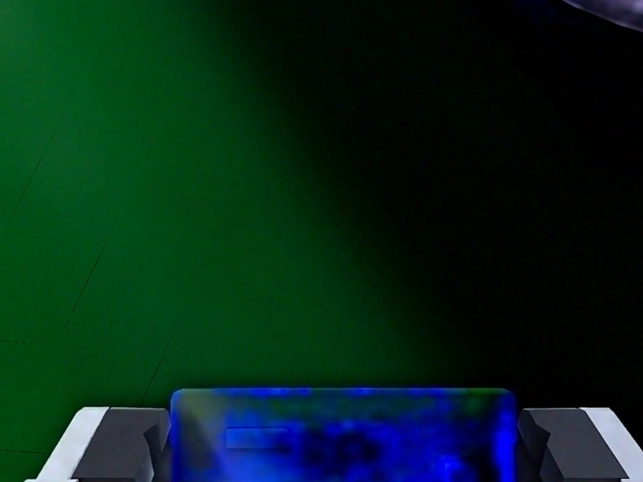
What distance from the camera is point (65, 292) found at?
0.107m

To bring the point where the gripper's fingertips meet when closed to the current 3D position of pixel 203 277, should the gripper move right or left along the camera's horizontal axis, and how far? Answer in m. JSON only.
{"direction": "left", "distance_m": 0.028}

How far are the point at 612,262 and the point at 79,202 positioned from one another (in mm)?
109

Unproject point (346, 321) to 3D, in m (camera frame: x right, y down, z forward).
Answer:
(0.005, 0.016, 0.105)

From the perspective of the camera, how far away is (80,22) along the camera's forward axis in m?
0.115

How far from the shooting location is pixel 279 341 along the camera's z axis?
0.342ft

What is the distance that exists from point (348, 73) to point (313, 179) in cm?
2.4

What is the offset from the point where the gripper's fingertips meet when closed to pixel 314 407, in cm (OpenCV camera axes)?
(-0.5, -0.4, 0.0)

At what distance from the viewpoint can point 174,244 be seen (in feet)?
0.353

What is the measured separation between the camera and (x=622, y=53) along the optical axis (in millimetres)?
101

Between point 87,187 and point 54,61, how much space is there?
0.030 meters

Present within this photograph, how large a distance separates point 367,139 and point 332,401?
53mm

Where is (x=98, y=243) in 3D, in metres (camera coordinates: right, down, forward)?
(-0.046, 0.000, 0.108)

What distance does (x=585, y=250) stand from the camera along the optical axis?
0.106 m

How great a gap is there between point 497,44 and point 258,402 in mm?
89

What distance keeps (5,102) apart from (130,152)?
3.0cm

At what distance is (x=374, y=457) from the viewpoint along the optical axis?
9.7 centimetres

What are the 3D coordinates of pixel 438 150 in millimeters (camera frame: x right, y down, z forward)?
(24, -19, 109)

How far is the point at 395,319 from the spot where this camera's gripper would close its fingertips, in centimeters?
2.3

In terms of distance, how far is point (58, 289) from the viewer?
107mm

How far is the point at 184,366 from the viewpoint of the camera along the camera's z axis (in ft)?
0.341
